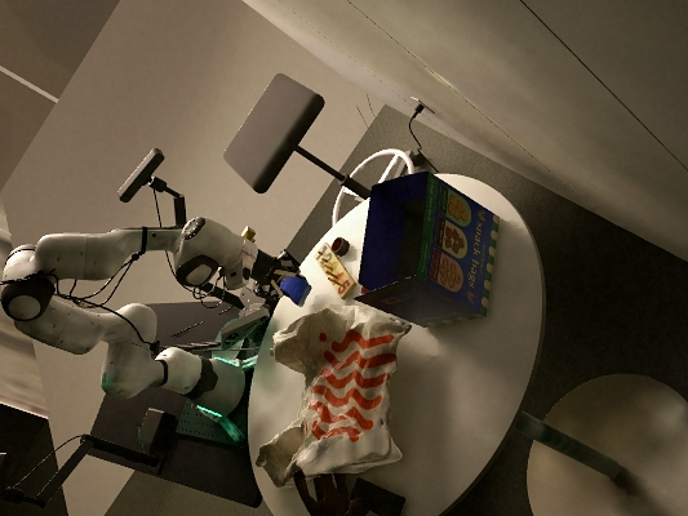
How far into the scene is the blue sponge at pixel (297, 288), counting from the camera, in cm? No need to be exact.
About 209 centimeters.
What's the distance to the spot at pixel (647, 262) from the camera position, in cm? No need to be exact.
About 270 centimeters.
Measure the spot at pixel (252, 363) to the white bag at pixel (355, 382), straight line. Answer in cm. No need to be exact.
About 60 centimeters.
